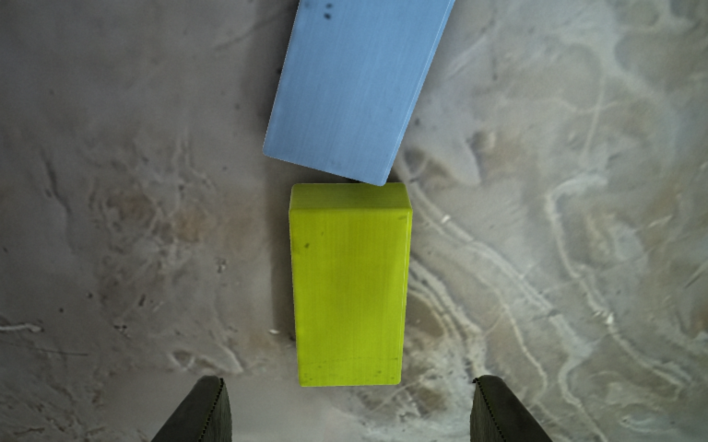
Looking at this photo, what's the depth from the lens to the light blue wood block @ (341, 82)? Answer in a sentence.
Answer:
From the viewpoint of this photo, the light blue wood block @ (341, 82) is 11cm away.
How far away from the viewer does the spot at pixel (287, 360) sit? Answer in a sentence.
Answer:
The estimated depth of the spot at pixel (287, 360) from the camera is 17cm.
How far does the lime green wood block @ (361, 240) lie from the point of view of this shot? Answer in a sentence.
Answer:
The depth at the lime green wood block @ (361, 240) is 13cm.
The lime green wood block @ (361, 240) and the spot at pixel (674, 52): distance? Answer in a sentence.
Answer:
The distance separating the lime green wood block @ (361, 240) and the spot at pixel (674, 52) is roughly 9cm.
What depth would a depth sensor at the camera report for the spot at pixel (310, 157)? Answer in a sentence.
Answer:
From the lens, the spot at pixel (310, 157) is about 12cm away.
